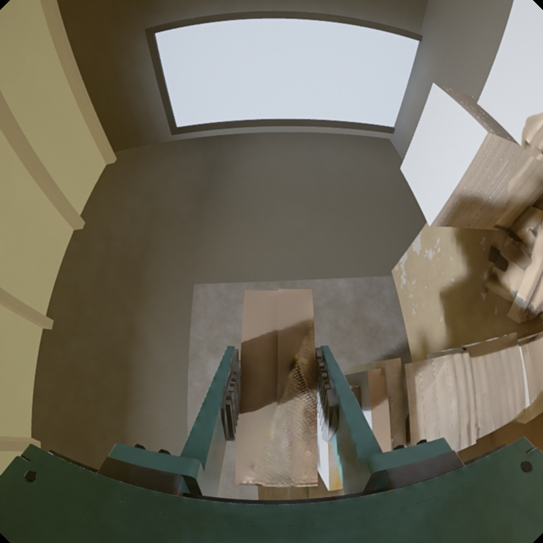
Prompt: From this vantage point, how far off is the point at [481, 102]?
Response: about 22 cm

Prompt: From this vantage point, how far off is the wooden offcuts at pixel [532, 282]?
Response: about 29 cm

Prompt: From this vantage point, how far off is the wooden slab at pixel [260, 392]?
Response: about 12 cm

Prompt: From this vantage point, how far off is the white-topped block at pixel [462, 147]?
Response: about 26 cm

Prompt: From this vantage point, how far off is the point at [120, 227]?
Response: about 160 cm

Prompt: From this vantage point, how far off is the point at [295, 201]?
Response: about 168 cm

